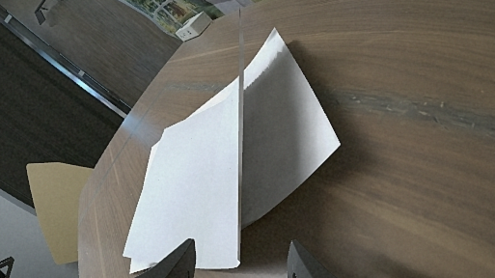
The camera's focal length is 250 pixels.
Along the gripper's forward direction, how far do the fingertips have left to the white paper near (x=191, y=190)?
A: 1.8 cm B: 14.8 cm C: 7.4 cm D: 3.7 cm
B
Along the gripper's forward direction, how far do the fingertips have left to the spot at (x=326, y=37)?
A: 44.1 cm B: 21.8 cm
B
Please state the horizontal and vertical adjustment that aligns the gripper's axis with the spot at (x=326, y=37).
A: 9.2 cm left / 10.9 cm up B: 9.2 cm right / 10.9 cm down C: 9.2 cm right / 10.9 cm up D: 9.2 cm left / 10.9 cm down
C
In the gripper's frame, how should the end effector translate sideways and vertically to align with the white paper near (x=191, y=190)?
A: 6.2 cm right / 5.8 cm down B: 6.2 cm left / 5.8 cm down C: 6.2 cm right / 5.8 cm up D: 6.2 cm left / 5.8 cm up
B
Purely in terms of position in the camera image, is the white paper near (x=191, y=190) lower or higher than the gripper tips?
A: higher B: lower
A
